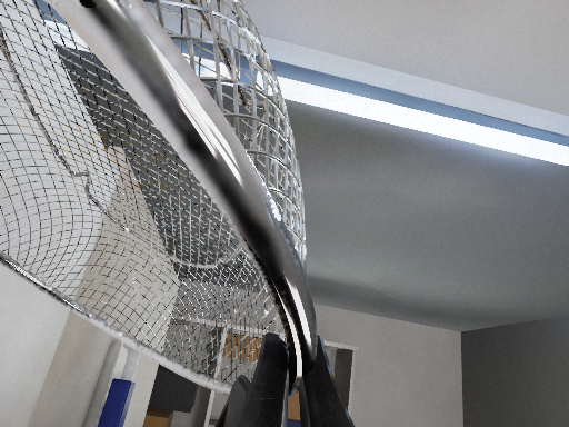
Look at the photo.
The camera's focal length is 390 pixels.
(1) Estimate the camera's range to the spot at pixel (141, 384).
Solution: 1357 mm
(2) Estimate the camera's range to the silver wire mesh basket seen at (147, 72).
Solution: 37 mm
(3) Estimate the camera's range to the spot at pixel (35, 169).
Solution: 416 mm
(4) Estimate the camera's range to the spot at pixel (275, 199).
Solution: 68 mm
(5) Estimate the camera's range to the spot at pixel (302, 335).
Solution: 75 mm
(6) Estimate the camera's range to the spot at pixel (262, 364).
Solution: 103 mm
